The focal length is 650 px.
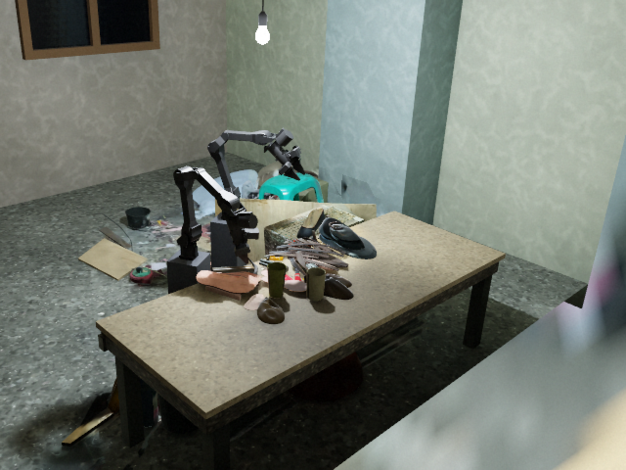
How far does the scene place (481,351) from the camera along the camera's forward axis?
3.147 m

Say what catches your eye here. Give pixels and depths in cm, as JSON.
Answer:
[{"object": "round red container", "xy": [139, 271], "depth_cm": 372.3}, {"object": "leather strips", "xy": [331, 263], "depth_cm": 279.3}, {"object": "green cup", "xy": [277, 283], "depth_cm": 249.9}, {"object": "tan board", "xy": [108, 254], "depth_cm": 402.0}]

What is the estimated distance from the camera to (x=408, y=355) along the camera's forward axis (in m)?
3.093

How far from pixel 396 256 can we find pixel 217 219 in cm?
90.8

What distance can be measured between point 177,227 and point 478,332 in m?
2.198

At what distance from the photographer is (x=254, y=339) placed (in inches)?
89.37

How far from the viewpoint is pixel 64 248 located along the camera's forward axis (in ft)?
13.513

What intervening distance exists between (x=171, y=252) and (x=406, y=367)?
1.778m

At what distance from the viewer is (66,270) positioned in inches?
151.34

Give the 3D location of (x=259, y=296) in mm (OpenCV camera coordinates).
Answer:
(-207, 238, 2539)

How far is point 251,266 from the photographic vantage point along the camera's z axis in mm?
2728

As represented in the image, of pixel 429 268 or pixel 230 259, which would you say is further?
pixel 230 259

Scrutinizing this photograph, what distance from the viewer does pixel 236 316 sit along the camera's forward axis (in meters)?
2.399

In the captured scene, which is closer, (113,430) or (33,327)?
(113,430)

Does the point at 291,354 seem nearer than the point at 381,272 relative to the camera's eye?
Yes

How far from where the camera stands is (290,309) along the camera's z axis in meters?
2.462

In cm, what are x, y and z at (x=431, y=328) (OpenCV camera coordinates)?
(60.5, 47.5, 332.0)

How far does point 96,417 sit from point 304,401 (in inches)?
33.45
